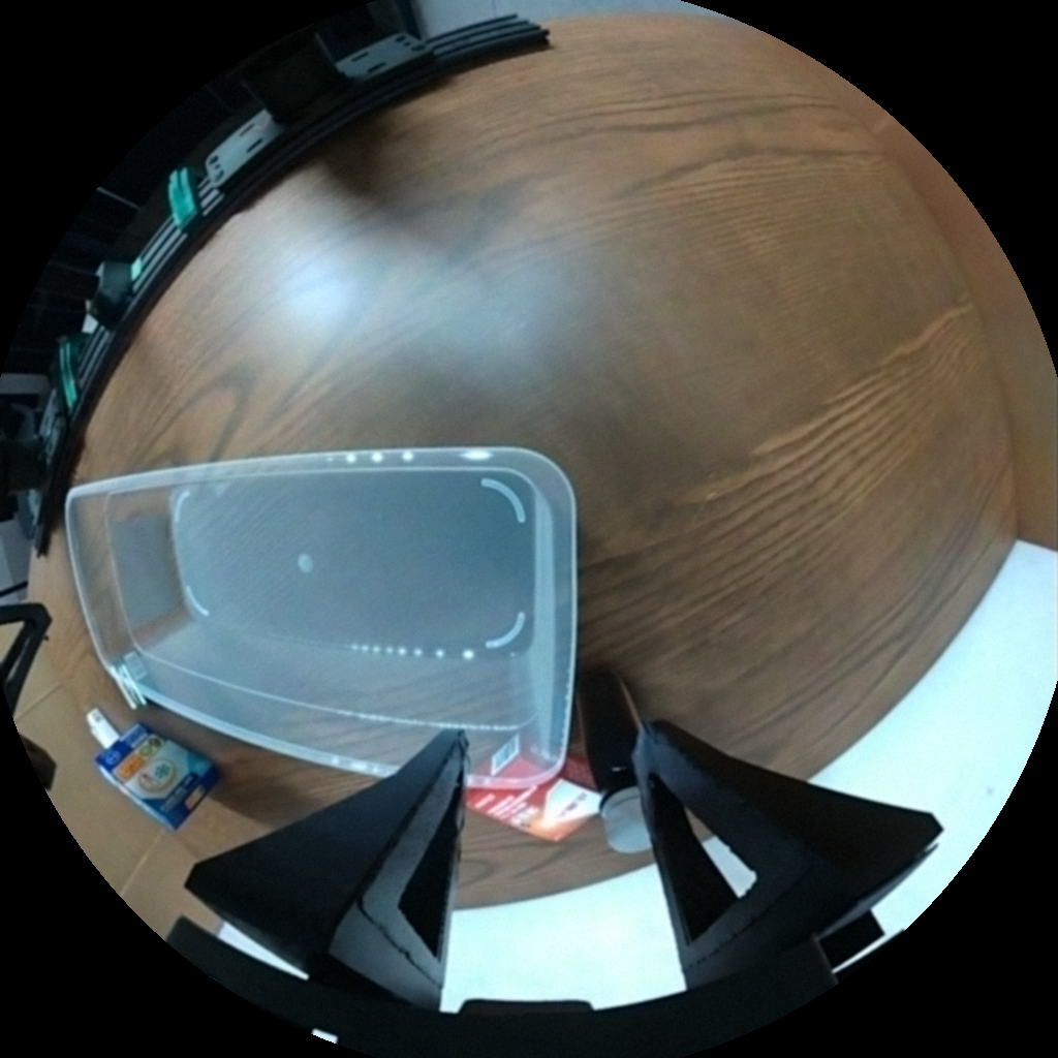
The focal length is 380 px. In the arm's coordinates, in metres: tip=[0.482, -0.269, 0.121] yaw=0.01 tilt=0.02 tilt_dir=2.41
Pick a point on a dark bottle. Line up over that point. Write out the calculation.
Dark bottle: pixel (612, 773)
Spot straight below the gripper: (550, 679)
Offset right in the picture ≈ 0.031 m
Offset up in the picture ≈ -0.068 m
Picture right, in the arm's axes = (cos(yaw), sin(yaw)) = (cos(0.01), sin(0.01)) = (1.000, 0.010)
Picture up, in the arm's axes = (-sin(yaw), cos(yaw)) = (-0.010, 1.000)
Move = offset right · picture right + offset up · picture up = 0.031 · (1.000, 0.010) + (-0.068) · (-0.010, 1.000) = (0.032, -0.068) m
Goal = tip + move = (0.482, -0.269) + (0.032, -0.068) = (0.514, -0.337) m
Length of the move = √(0.032² + (-0.068)²) = 0.075 m
Lined up to begin with (within 0.02 m)? 0.075 ≥ 0.02, so no
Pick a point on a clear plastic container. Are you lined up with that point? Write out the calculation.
Clear plastic container: pixel (375, 551)
Spot straight below the gripper: (550, 679)
Offset right in the picture ≈ -0.100 m
Offset up in the picture ≈ 0.020 m
Picture right, in the arm's axes = (cos(yaw), sin(yaw)) = (cos(0.01), sin(0.01)) = (1.000, 0.010)
Picture up, in the arm's axes = (-sin(yaw), cos(yaw)) = (-0.010, 1.000)
Move = offset right · picture right + offset up · picture up = -0.100 · (1.000, 0.010) + 0.020 · (-0.010, 1.000) = (-0.100, 0.019) m
Goal = tip + move = (0.482, -0.269) + (-0.100, 0.019) = (0.382, -0.250) m
Length of the move = √((-0.100)² + 0.019²) = 0.102 m
Lined up (within 0.02 m)? 0.102 ≥ 0.02, so no
